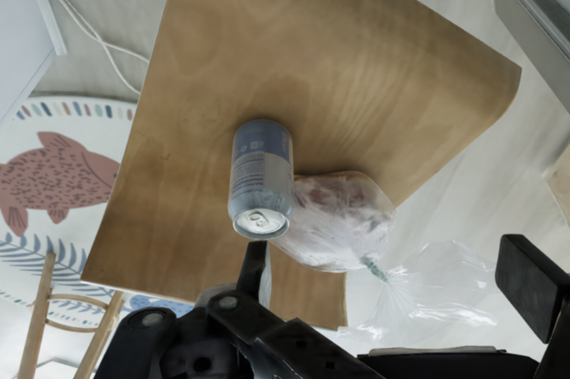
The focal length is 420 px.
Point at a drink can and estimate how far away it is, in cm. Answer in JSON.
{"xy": [262, 191], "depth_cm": 38.8}
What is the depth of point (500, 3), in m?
0.807
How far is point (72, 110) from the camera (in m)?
1.117
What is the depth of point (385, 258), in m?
1.754
